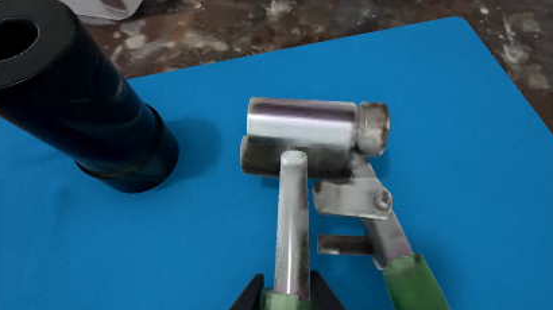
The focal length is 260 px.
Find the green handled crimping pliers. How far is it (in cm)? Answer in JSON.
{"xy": [314, 142], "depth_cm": 11.1}
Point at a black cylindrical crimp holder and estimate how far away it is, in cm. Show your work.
Location: (77, 105)
Edge pixels: (36, 137), (97, 42)
Apparent size = sqrt((97 - 36)^2 + (137 - 42)^2) = 113 px
Real size: about 3.9 cm
Depth = focal length * real size / apparent size = 260 * 3.9 / 113 = 9.0 cm
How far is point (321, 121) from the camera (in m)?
0.108
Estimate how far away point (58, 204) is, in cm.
13.9
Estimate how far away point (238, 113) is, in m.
0.163
